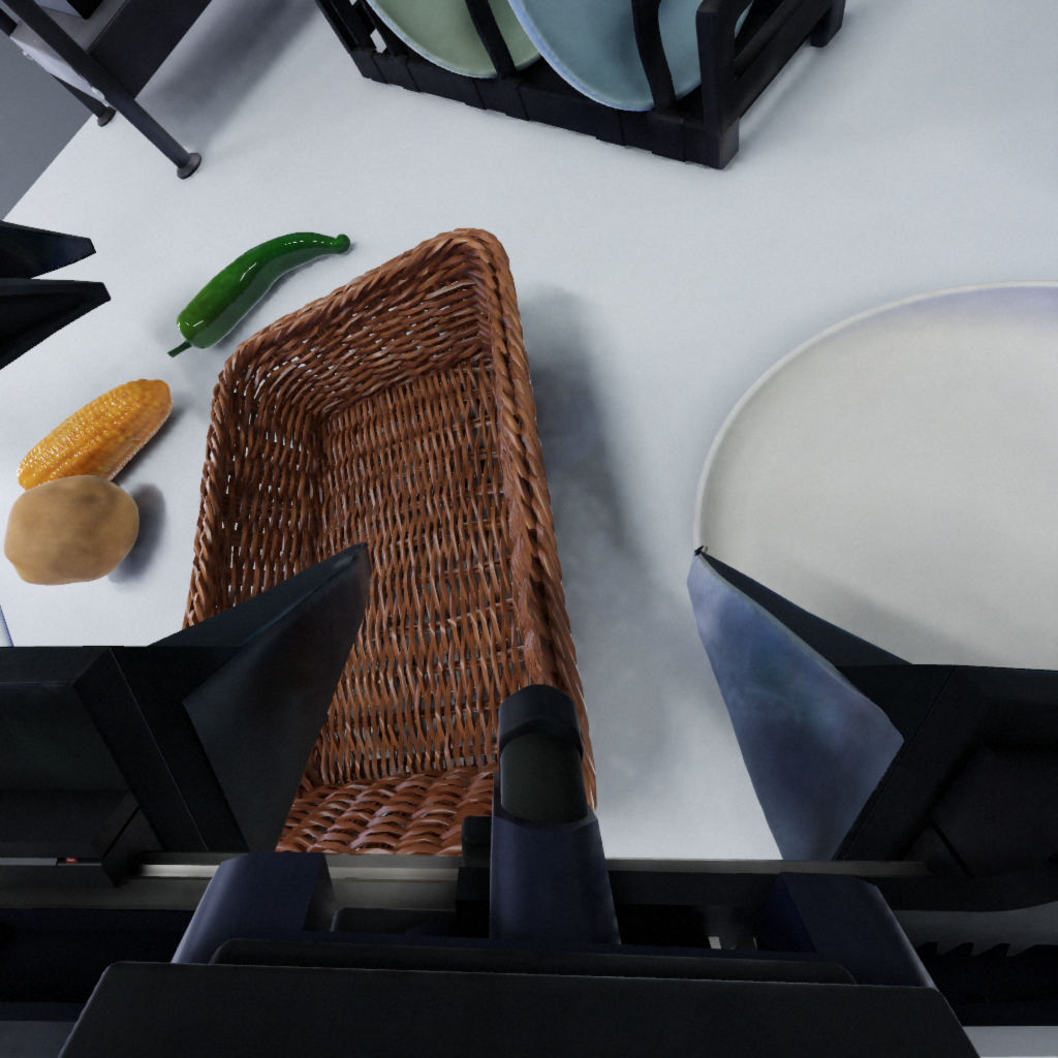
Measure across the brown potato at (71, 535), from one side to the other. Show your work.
True span: about 7.5 cm
Edge pixels: (64, 477), (77, 582)
Span in the image = sqrt((77 - 64)^2 + (582 - 477)^2) = 106 px
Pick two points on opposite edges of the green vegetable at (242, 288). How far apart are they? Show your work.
True span: about 13.7 cm
Edge pixels: (179, 334), (321, 233)
Span in the image = sqrt((321 - 179)^2 + (334 - 233)^2) = 174 px
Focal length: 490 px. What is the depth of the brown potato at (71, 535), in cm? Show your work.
Depth = focal length * true span / span in the image = 490 * 7.5 / 106 = 34.7 cm
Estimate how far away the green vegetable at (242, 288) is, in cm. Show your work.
Depth = focal length * true span / span in the image = 490 * 13.7 / 174 = 38.6 cm
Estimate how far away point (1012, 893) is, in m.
0.050
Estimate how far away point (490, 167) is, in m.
0.356
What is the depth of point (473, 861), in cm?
6.0
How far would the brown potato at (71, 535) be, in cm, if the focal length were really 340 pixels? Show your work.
Depth = focal length * true span / span in the image = 340 * 7.5 / 106 = 24.1 cm
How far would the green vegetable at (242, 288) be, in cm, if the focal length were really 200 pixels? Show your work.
Depth = focal length * true span / span in the image = 200 * 13.7 / 174 = 15.7 cm
